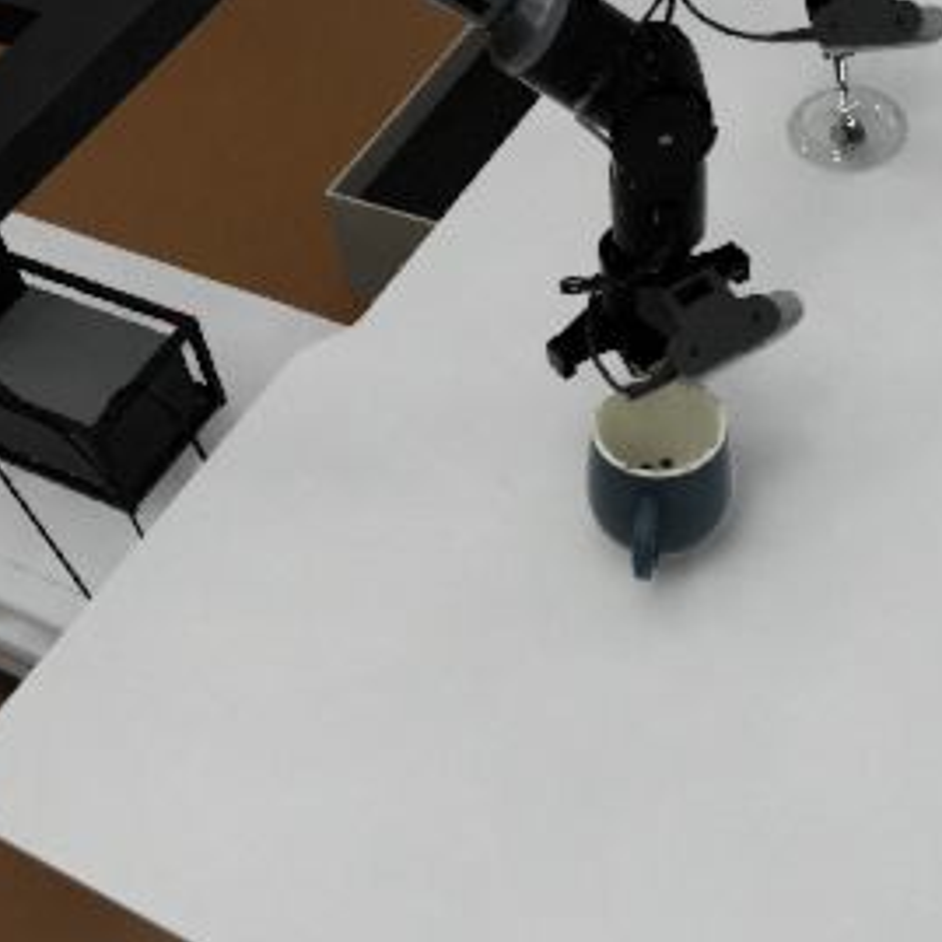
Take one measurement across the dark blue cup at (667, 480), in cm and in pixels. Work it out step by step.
Actual span ≈ 9.1 cm
Edges: (585, 490), (735, 472)
Apparent span = sqrt((735 - 585)^2 + (490 - 472)^2) = 151 px
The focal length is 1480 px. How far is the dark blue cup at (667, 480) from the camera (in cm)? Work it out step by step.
Depth = focal length * actual span / apparent span = 1480 * 9.1 / 151 = 89.2 cm
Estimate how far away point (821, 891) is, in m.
0.805
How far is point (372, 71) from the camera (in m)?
2.457
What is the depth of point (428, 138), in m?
2.132
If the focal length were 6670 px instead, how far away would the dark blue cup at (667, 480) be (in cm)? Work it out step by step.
Depth = focal length * actual span / apparent span = 6670 * 9.1 / 151 = 402.0 cm
